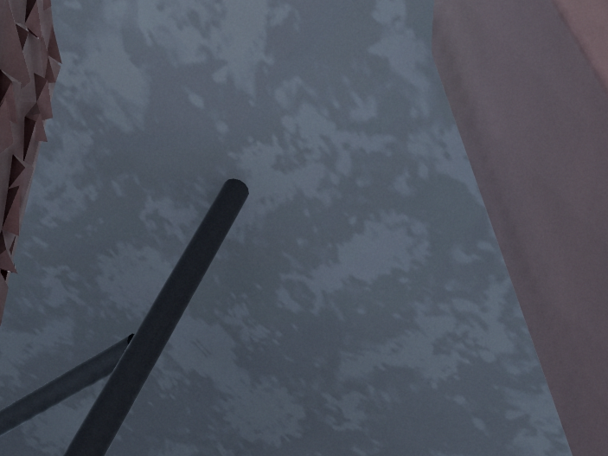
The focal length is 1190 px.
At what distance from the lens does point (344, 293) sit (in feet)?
3.640

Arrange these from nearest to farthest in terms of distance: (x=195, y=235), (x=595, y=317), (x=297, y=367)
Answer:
(x=595, y=317) → (x=195, y=235) → (x=297, y=367)

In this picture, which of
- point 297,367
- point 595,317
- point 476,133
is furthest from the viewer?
point 297,367

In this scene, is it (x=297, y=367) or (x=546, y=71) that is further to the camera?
(x=297, y=367)

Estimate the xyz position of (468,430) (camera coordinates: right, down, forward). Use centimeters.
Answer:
(15.7, 19.4, 116.5)

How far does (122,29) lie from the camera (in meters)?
1.011

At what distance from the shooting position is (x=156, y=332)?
0.901 m

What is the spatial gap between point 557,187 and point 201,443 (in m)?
1.229

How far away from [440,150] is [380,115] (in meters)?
0.058

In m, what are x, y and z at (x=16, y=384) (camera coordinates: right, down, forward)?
(-0.310, 0.169, 1.280)

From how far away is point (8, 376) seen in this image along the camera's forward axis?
1.276 meters

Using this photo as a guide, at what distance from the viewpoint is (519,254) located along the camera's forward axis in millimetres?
70

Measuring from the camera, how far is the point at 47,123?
3.549 feet

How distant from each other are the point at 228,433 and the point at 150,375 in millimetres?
101

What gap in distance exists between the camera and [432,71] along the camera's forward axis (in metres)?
0.966

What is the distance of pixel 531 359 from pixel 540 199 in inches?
41.76

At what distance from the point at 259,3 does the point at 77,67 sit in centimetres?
18.4

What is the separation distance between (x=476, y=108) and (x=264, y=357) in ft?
3.626

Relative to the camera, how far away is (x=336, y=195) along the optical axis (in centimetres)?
105.3

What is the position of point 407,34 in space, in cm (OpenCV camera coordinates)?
(8.3, -15.4, 95.3)

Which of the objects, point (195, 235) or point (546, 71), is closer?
point (546, 71)

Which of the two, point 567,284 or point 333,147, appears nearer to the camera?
point 567,284

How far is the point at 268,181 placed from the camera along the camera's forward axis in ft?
3.481
